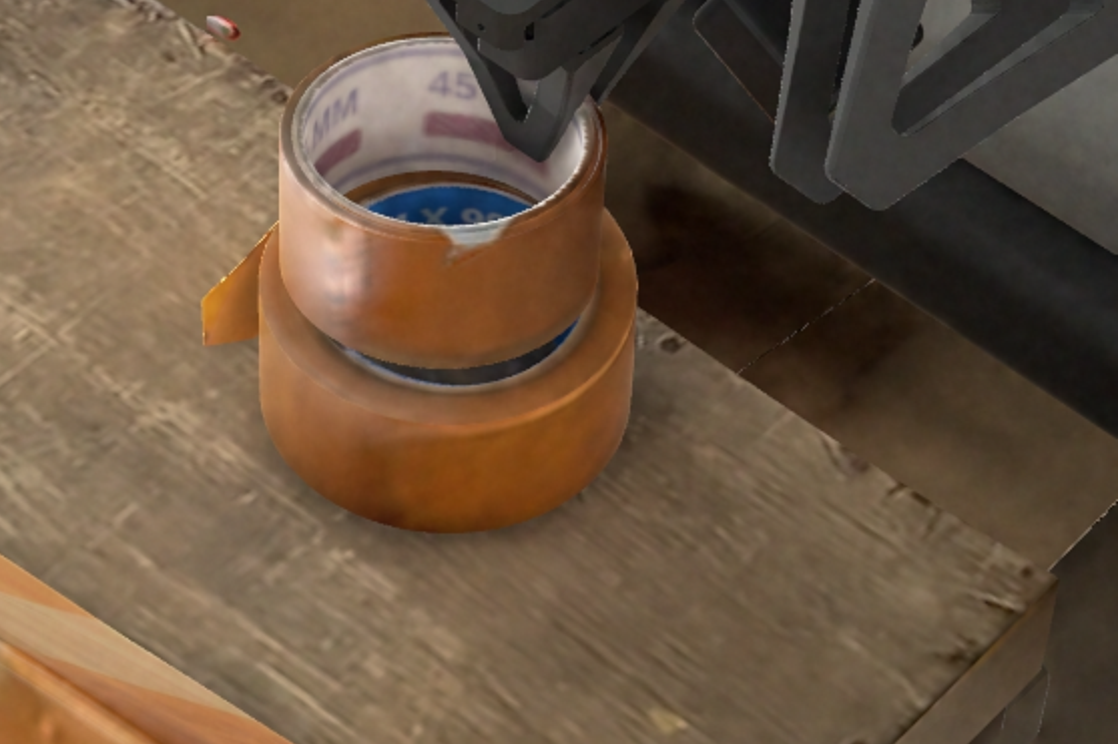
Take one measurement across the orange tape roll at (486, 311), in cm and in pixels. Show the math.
Actual size ≈ 8.7 cm
Edge pixels: (278, 200), (603, 200)
Size in pixels = 603 − 278 = 325 px
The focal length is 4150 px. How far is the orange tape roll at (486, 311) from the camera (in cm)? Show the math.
Distance = focal length × actual size / size in pixels = 4150 × 8.7 / 325 = 111.1 cm
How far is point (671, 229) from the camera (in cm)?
160.3
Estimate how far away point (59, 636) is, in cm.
101.7
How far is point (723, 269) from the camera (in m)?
1.589
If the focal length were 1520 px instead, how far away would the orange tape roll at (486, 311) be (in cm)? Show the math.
Distance = focal length × actual size / size in pixels = 1520 × 8.7 / 325 = 40.7 cm
